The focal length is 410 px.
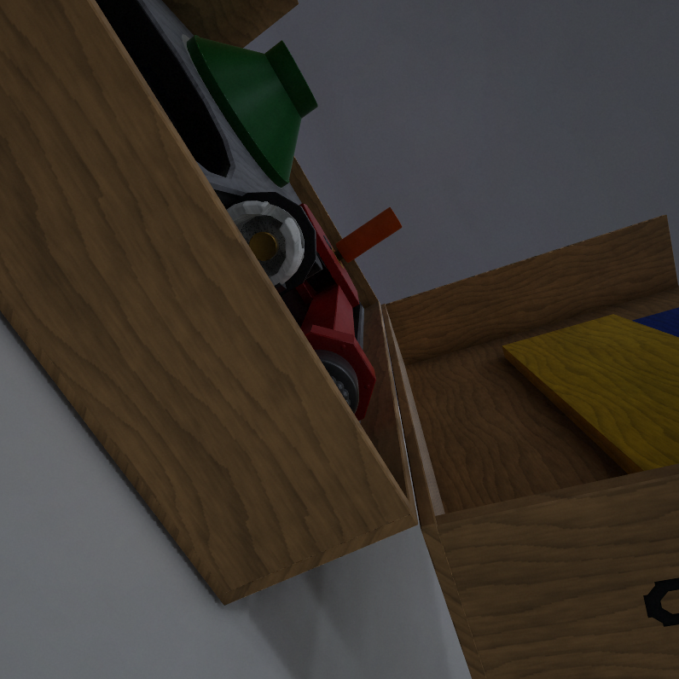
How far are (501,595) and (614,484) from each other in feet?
0.094

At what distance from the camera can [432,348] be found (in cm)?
28.7

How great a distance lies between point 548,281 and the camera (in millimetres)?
271

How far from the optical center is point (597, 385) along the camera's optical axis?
6.86 inches

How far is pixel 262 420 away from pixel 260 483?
13mm

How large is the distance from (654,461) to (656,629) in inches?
2.49

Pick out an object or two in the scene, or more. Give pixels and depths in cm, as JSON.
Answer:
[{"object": "orange cylinder", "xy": [383, 221], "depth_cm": 22.3}, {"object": "lamp shade", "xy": [274, 97], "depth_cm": 18.2}]

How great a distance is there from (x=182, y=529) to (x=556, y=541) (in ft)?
0.222

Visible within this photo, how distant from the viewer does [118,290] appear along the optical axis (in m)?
0.066

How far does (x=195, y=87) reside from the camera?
152 millimetres

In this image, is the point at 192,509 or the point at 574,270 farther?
the point at 574,270

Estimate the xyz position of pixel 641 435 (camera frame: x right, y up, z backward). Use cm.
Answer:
(9.7, -3.1, -13.8)

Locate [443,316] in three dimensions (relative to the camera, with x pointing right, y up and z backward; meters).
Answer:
(0.069, 0.015, -0.281)

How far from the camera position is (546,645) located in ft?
0.260

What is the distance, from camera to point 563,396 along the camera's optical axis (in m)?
0.175

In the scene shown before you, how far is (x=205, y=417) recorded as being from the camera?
0.234 feet

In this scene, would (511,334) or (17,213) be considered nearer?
(17,213)

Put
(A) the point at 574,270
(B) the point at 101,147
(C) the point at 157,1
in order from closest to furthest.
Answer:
1. (B) the point at 101,147
2. (C) the point at 157,1
3. (A) the point at 574,270
